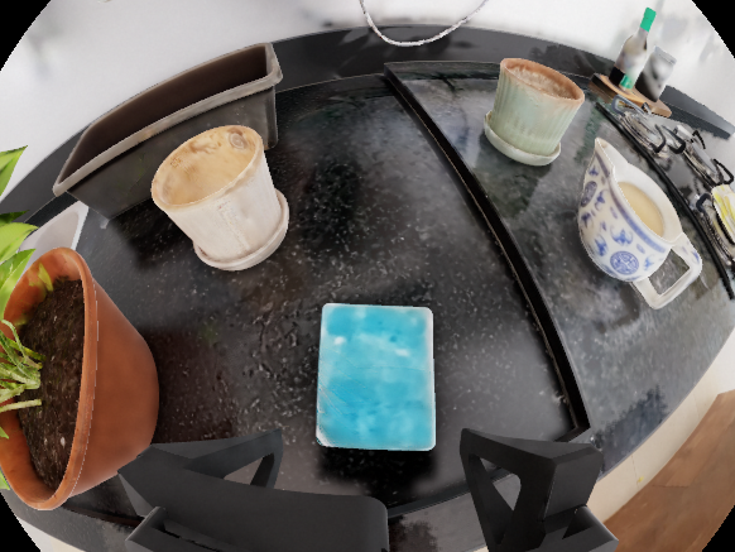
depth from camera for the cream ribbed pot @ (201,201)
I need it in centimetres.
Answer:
It's about 17.2 cm away.
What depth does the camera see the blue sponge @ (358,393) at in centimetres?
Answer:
18.4 cm from the camera.
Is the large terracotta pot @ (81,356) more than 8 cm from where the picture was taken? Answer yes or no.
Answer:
yes
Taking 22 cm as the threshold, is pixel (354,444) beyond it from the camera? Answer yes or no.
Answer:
no
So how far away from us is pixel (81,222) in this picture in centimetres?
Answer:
The camera is 31.1 cm from pixel (81,222).
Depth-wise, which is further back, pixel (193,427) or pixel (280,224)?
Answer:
Pixel (280,224) sits farther back.
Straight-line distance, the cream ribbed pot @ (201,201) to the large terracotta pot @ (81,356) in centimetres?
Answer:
I'd say 15.3 cm.
